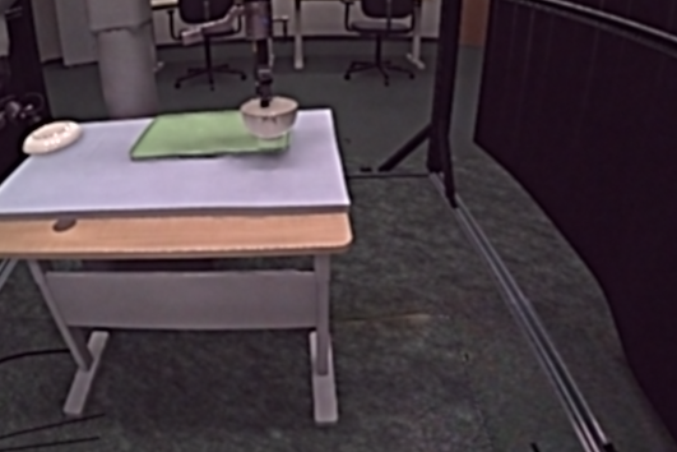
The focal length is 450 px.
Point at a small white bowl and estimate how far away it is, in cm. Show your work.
Location: (251, 113)
Endpoints: (242, 118), (295, 118)
Apparent size = 295 − 242 = 53 px
Actual size ≈ 10.4 cm
Distance = focal length × actual size ÷ apparent size = 450 × 10.4 ÷ 53 = 88.3 cm
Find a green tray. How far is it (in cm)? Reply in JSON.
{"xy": [198, 129], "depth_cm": 109.4}
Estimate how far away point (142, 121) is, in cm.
116.8
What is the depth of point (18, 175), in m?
0.902
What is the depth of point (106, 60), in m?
1.163
